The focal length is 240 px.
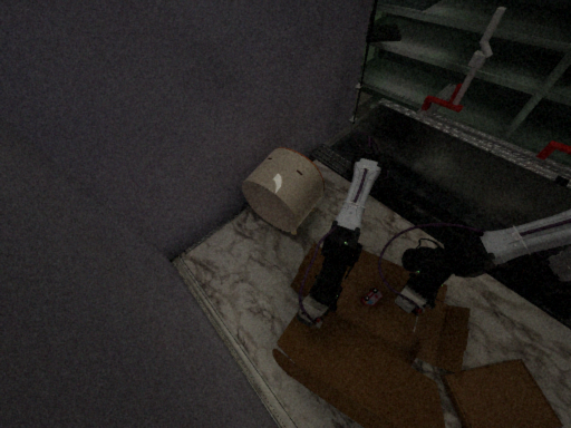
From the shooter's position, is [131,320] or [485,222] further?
[485,222]

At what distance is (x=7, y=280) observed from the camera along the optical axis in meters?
0.179

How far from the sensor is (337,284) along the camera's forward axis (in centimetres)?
53.3

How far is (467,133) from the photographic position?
116.0 centimetres

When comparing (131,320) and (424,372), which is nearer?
(131,320)

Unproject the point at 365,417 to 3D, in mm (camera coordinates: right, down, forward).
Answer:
(147, 376, 447)

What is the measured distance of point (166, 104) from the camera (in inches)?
23.01

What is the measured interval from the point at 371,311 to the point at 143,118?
2.653 feet

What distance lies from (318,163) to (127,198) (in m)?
0.753

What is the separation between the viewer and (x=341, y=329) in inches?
26.45

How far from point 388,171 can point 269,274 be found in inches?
26.12

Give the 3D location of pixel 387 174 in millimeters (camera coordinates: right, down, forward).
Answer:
(433, -168, 1025)

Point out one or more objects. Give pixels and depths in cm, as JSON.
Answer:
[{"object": "red toy car", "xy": [376, 294], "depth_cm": 73.7}, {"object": "drum shaped container", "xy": [284, 200], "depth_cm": 71.1}]

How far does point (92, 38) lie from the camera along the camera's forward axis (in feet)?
1.422

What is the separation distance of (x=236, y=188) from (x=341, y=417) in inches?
30.33

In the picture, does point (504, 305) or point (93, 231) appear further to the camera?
point (504, 305)

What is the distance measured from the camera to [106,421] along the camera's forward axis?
169 mm

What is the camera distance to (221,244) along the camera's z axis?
90.4 cm
